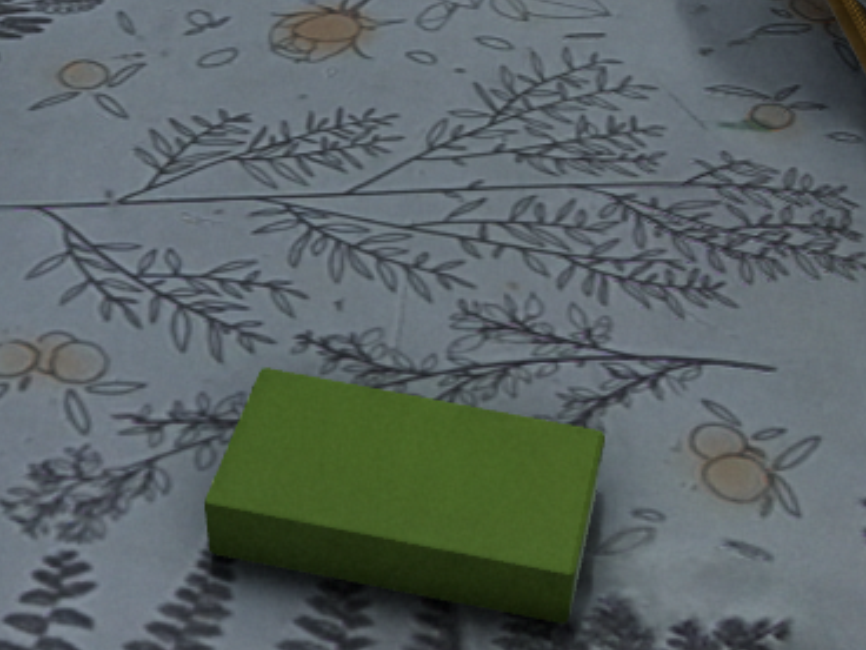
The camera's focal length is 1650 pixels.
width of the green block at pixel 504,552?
3.0 cm

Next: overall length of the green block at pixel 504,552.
5.3 cm

